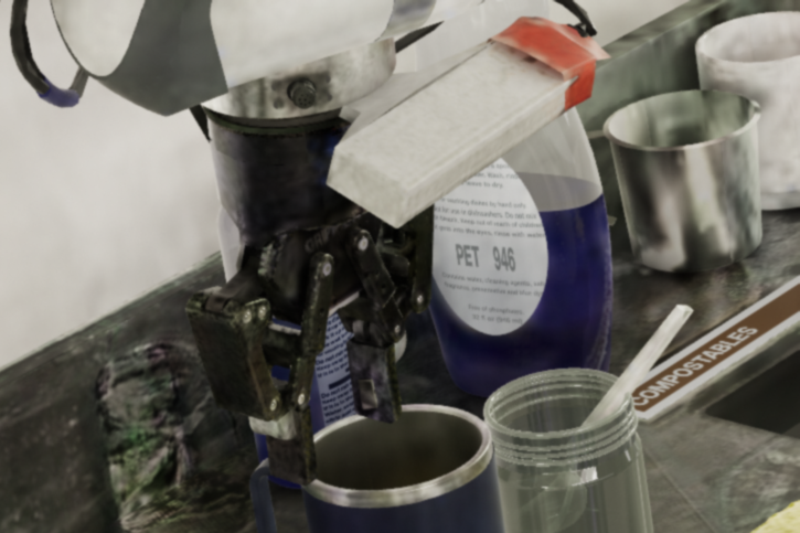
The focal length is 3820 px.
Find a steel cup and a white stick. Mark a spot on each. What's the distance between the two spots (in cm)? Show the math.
Steel cup: pixel (682, 209), depth ≈ 208.1 cm
White stick: pixel (632, 373), depth ≈ 177.0 cm
Difference across the image ≈ 10.4 cm
Depth difference = 208.1 - 177.0 = 31.1 cm
Distance = sqrt(difference across the image^2 + depth difference^2) = sqrt(10.4^2 + 31.1^2) = 32.8 cm
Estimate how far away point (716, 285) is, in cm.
208.3
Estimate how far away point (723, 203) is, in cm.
208.2
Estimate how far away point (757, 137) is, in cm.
209.6
